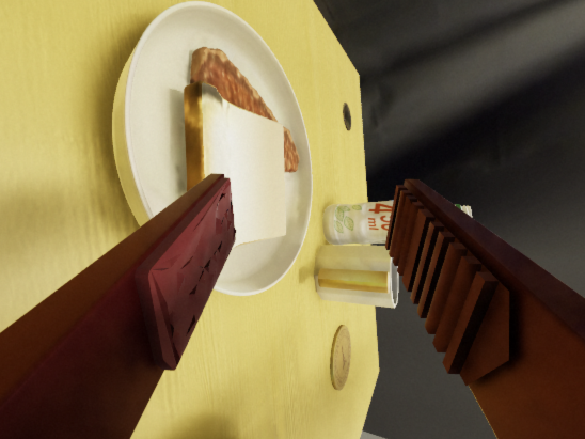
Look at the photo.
**Question:** How do the white mug located at (x=377, y=278) and the round cork coaster located at (x=342, y=369) compare, which is closer to the camera?
**Answer:** The white mug

**Question:** Please determine how far apart pixel (x=300, y=120) and pixel (x=296, y=129) are. (in centimeters)
**Answer:** 1.1 centimeters

**Question:** depth from camera for pixel (x=300, y=120)
(in centimeters)
**Answer:** 28.4 centimeters

**Question:** What's the z-distance of pixel (x=235, y=128) from the camera (centimeters)?
**Answer:** 19.0 centimeters

**Question:** Which is the more distant of pixel (x=357, y=283) and pixel (x=154, y=85)?
**Answer:** Pixel (x=357, y=283)

**Question:** At what distance from the camera does pixel (x=296, y=129) appear (centimeters)?
**Answer:** 29.0 centimeters

